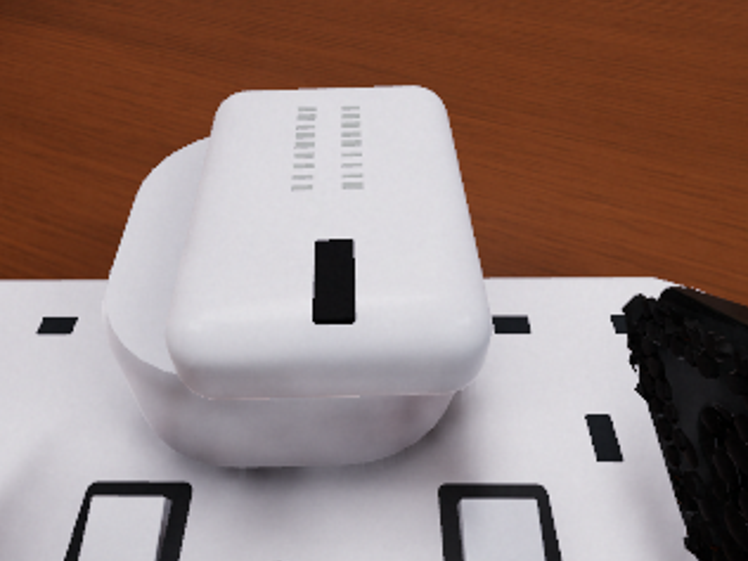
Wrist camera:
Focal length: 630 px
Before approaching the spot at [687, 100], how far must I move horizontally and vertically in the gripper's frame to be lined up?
Right: 125mm / down: 20mm.
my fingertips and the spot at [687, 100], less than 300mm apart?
Yep.
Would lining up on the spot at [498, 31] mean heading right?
Yep.
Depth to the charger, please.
86mm.
